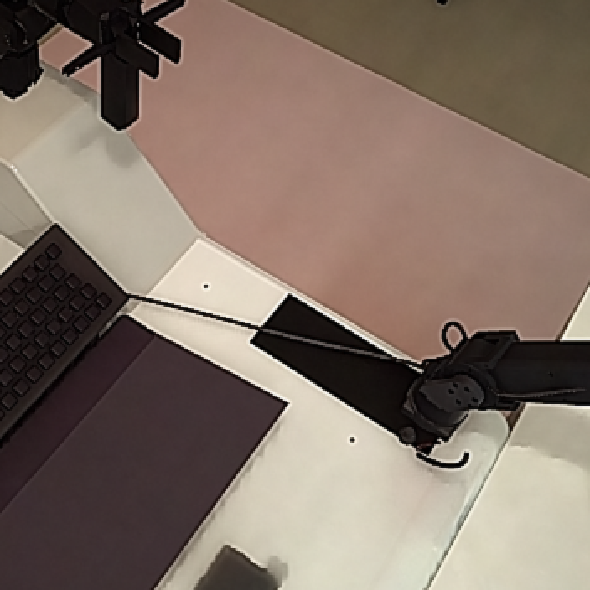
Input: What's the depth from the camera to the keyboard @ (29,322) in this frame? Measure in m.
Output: 1.044
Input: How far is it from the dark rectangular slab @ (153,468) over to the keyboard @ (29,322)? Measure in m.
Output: 0.198
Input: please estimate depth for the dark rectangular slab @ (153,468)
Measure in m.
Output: 1.019
